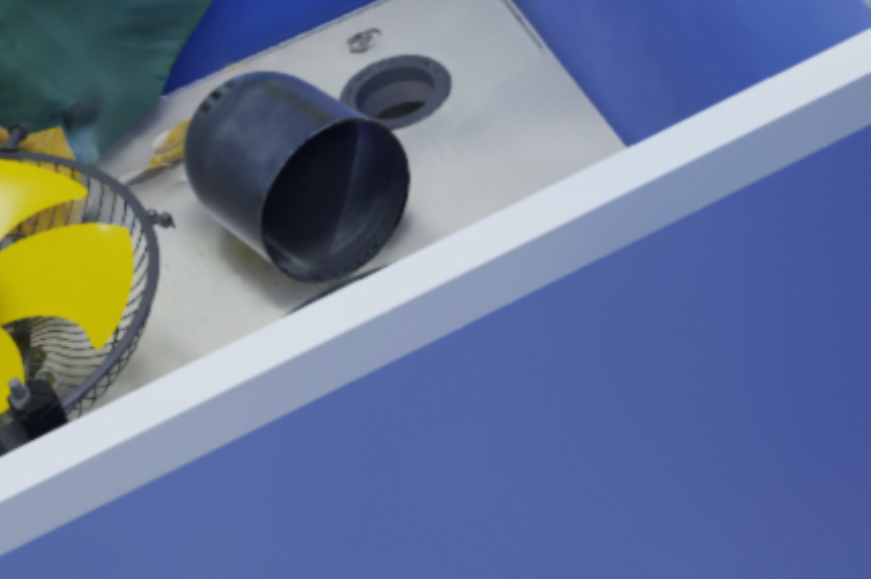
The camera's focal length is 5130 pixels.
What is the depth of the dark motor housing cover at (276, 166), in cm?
327.3
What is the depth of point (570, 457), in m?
2.564
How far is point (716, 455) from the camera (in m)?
2.603
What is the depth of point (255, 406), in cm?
246.2
